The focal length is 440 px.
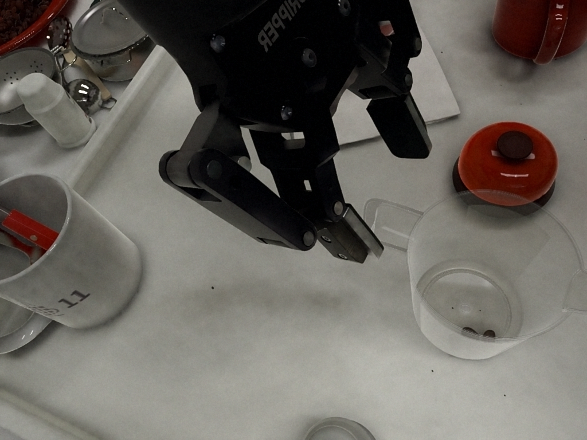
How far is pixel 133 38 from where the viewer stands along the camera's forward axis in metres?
0.450

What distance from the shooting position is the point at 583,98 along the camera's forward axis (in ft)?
1.159

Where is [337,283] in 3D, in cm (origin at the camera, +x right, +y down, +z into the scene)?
(3.2, 4.6, 31.5)

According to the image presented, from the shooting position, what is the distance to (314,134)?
153 mm

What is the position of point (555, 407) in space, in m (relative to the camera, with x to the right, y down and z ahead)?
(0.152, 0.109, 0.254)

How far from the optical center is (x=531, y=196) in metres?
0.296

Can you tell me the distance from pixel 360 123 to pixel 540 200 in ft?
0.499

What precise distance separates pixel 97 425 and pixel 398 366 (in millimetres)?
206

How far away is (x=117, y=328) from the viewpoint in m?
0.330

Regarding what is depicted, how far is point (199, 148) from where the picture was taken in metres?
0.134

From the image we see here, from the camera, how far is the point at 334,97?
6.57 inches

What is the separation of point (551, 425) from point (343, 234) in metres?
0.181

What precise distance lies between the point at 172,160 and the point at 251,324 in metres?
0.198

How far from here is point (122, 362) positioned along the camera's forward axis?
0.316 m

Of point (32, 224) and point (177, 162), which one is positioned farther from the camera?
point (32, 224)

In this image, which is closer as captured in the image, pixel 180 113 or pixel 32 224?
pixel 32 224

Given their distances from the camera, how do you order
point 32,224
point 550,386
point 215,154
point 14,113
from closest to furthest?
point 215,154 < point 550,386 < point 32,224 < point 14,113
